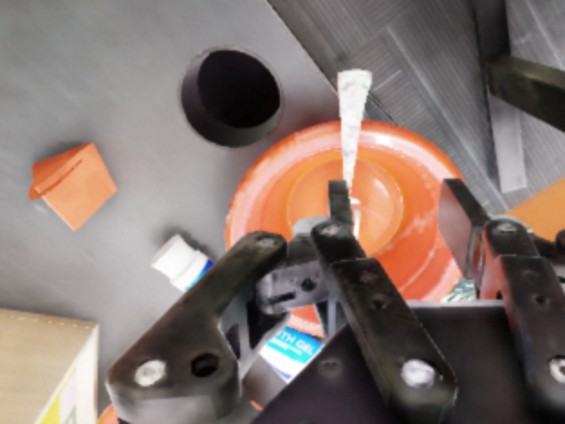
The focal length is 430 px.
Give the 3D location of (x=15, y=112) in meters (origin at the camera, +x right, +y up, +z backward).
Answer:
(-0.191, 0.073, -0.326)

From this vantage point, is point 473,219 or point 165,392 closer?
point 165,392

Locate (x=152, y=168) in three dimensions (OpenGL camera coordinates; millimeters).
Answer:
(-98, 34, -341)

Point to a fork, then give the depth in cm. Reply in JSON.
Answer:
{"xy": [349, 98], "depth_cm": 23.2}

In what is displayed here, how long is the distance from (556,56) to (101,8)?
1044 millimetres

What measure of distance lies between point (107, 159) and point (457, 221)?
10.91 inches

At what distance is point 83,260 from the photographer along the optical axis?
383 mm

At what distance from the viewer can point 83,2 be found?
0.29 metres

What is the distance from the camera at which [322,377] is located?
84 millimetres

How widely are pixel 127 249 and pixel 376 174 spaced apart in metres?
0.21

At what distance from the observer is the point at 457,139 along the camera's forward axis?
106.3cm

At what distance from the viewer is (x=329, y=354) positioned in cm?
8.9

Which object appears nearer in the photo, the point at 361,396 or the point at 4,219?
the point at 361,396

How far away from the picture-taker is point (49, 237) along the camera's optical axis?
0.37m

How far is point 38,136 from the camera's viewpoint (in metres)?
0.33

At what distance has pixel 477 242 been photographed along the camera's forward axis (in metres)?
0.13

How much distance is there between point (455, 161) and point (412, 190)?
0.85 metres

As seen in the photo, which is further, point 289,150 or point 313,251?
point 289,150
